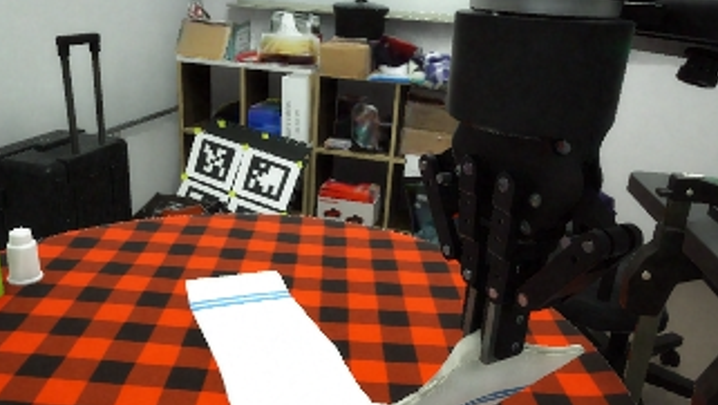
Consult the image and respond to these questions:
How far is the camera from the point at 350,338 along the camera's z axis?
0.745m

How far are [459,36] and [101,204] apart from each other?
1820 mm

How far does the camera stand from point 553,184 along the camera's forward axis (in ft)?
0.838

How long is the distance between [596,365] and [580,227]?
21.48 inches

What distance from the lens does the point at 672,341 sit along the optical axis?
6.621ft

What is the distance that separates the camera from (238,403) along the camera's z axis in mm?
608

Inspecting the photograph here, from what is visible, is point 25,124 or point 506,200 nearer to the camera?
point 506,200

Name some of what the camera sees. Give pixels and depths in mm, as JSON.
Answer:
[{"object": "white container", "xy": [25, 260], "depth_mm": 804}, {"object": "white towel", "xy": [278, 388], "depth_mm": 637}]

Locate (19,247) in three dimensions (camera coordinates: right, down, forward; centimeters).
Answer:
(-46.0, 6.1, 79.7)

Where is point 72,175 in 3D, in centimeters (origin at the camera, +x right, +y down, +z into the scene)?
(-82.0, -7.7, 168.9)

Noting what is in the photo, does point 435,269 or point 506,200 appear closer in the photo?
point 506,200

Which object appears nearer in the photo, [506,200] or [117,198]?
[506,200]

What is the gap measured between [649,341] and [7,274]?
2.760 ft

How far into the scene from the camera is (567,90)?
0.238 m

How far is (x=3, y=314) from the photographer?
73.9cm

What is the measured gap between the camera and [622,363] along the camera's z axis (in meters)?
1.834

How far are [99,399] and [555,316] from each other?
0.587m

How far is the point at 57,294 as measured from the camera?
31.28 inches
